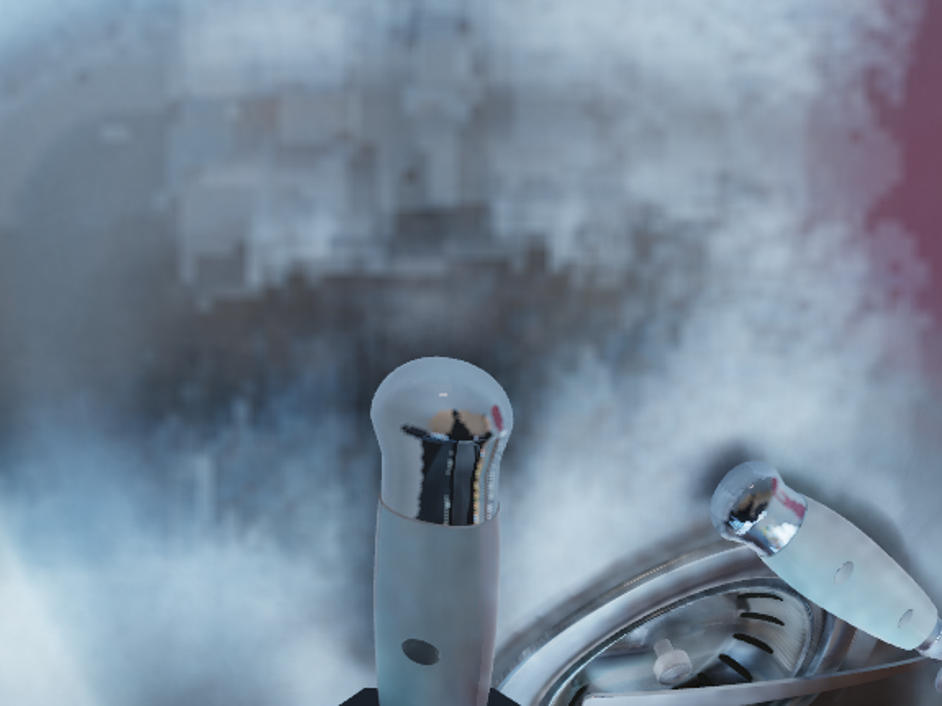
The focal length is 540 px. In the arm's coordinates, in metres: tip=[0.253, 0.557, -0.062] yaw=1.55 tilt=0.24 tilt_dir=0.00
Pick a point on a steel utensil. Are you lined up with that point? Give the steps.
Steel utensil: pixel (713, 695)
Going straight down, the gripper lands at: (436, 671)
Error right in the image: about 0.079 m
Error up in the image: about -0.036 m
Image right, in the arm's axes = (cos(yaw), sin(yaw)) = (cos(1.55), sin(1.55)) = (0.021, 1.000)
Image up, in the arm's axes = (-sin(yaw), cos(yaw)) = (-1.000, 0.021)
Move = error right * image right + error up * image up = 0.079 * (0.021, 1.000) + (-0.036) * (-1.000, 0.021) = (0.038, 0.078) m
Target = tip + move = (0.253, 0.557) + (0.038, 0.078) = (0.291, 0.635) m
Length of the move = sqrt(0.038^2 + 0.078^2) = 0.087 m
Lined up (within 0.02 m)? 0.087 >= 0.02, so no
